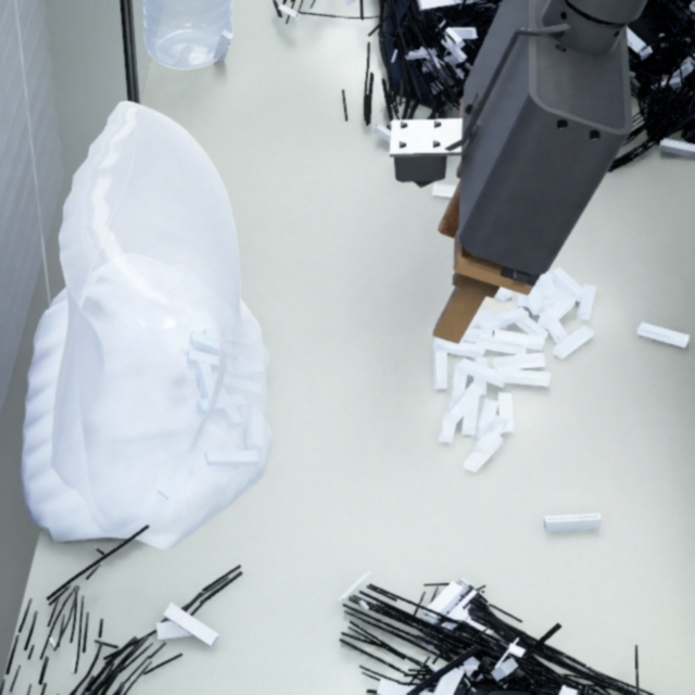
depth of the point at x=652, y=9
Give it in inches. Format: JSON
Answer:
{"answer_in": 61}
Which is the more faraway one, the point at x=608, y=655 or the point at x=258, y=288? Format: JSON
Answer:
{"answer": "point at x=258, y=288"}
Camera distance of the white connector @ x=585, y=519 (inches)? Format: JSON
Answer:
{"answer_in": 47}
Determine whether the point at x=276, y=594 is located at a distance greater than 20 inches from the camera. Format: JSON
Answer:
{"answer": true}
